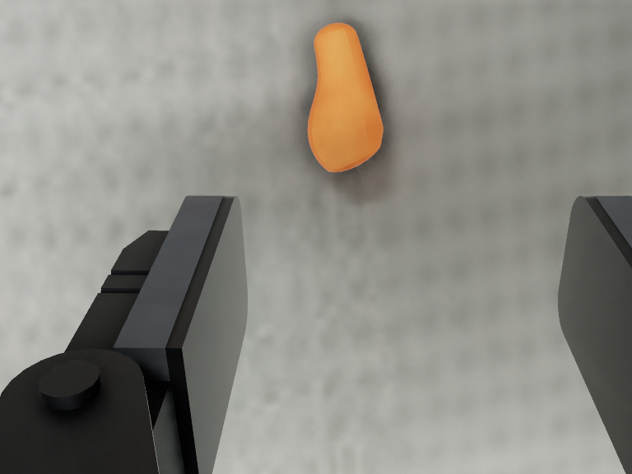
Tell me how far into the scene the point at (x=293, y=356) sits, measured from the camera. (in mm)
182 millimeters
Depth of the point at (x=93, y=261) from the viewer? (in mm)
177 millimeters
The point at (x=425, y=111) and the point at (x=93, y=261): distance? (in mm)
85 millimeters
Is it the point at (x=609, y=384) or the point at (x=510, y=148) that's farther from the camera?
The point at (x=510, y=148)
Estimate, in the real 3D scene, the distance from the point at (x=510, y=148) to the point at (x=293, y=356). (in mm)
72 millimeters
